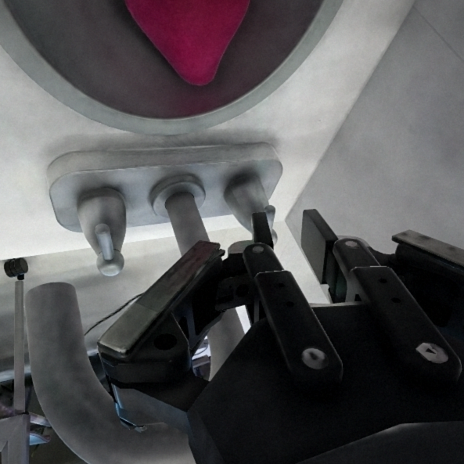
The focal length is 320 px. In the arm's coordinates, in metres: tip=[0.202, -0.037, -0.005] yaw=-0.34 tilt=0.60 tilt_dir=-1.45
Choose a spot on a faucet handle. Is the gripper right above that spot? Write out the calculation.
Faucet handle: at (102, 219)
Going straight down, the gripper lands at: (231, 133)
Error right in the image ≈ -0.091 m
Error up in the image ≈ -0.003 m
Image right, in the arm's axes = (cos(yaw), sin(yaw)) = (cos(-0.34), sin(-0.34)) = (0.943, -0.333)
Image up, in the arm's axes = (-sin(yaw), cos(yaw)) = (0.333, 0.943)
Move = error right × image right + error up × image up = -0.091 × (0.943, -0.333) + (-0.003) × (0.333, 0.943) = (-0.087, 0.027) m
Target = tip + move = (0.202, -0.037) + (-0.087, 0.027) = (0.115, -0.010) m
Distance to move = √((-0.087)² + 0.027²) = 0.091 m
Lined up (within 0.02 m)? 0.091 ≥ 0.02, so no
